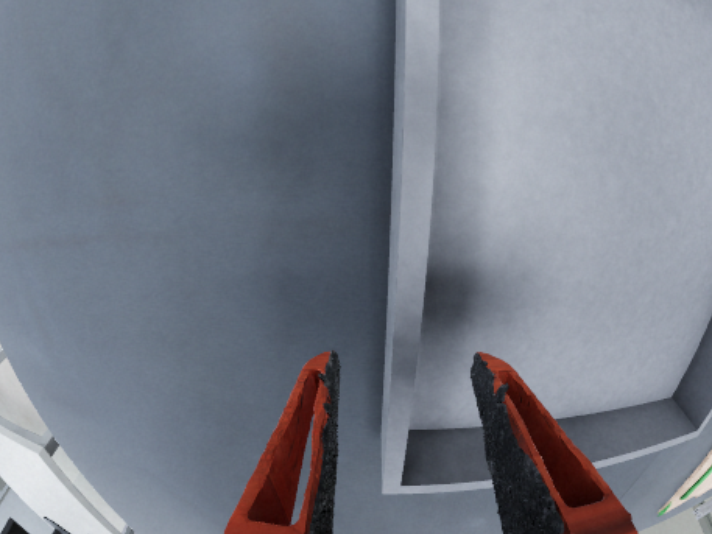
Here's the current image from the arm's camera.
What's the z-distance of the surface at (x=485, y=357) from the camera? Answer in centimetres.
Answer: Maybe 9.5 centimetres.
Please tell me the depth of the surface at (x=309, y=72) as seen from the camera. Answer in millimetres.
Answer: It's roughly 107 millimetres from the lens.
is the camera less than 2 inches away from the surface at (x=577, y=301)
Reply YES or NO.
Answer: NO
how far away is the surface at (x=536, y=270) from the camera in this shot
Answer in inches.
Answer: I'd say 5.0 inches.
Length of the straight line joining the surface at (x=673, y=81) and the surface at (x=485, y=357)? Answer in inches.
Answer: Around 5.7 inches, point to point.
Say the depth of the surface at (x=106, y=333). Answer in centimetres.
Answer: Somewhere near 15.8 centimetres.
